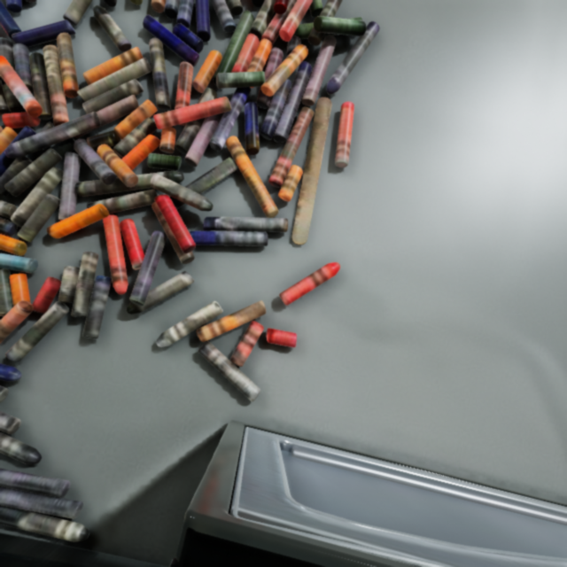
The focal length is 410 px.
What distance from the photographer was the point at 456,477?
0.223 meters

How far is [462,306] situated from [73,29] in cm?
28.6

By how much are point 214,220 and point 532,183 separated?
0.197 m

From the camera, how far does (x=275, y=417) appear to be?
22.9 centimetres

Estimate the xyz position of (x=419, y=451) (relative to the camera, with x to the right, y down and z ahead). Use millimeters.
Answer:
(76, 93, 230)

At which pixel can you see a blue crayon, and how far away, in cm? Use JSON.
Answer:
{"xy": [172, 39], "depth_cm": 25.0}

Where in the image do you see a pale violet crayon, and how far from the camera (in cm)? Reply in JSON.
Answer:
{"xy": [65, 203], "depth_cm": 23.2}

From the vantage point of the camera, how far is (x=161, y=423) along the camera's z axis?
226mm

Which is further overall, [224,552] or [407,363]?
[407,363]

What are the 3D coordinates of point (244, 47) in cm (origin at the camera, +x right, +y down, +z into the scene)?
(-2.4, -14.4, 25.2)

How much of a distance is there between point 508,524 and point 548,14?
1.011ft

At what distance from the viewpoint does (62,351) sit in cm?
22.9

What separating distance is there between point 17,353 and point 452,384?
0.239 meters

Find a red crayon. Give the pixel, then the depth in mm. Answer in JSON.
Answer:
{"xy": [133, 248], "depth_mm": 230}

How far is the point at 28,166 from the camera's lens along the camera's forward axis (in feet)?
0.749

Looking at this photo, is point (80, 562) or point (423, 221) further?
point (423, 221)

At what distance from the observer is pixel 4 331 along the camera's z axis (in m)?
0.218

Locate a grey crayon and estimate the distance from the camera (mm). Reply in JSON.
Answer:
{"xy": [70, 277], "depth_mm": 227}

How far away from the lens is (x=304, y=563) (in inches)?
3.19

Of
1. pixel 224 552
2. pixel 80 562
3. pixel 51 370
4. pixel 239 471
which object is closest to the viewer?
pixel 224 552

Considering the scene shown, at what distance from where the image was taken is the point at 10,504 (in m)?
0.209

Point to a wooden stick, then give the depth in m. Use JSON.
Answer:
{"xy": [317, 137], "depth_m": 0.251}
